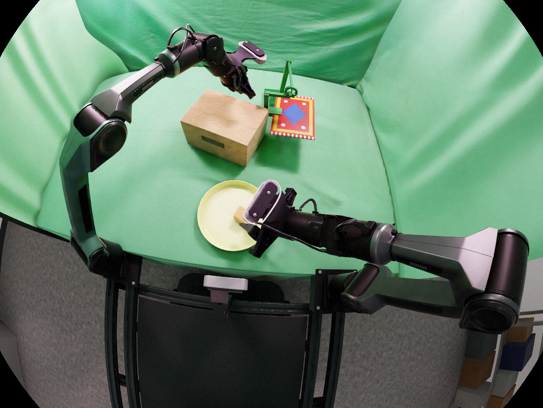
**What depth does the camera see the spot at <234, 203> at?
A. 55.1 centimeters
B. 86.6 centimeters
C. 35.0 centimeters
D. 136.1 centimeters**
A.

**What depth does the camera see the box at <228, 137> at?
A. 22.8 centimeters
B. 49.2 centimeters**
B.

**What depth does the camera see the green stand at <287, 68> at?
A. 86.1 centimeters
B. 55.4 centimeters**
B.

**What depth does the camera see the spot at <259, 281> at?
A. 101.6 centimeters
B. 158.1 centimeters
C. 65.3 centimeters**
A.

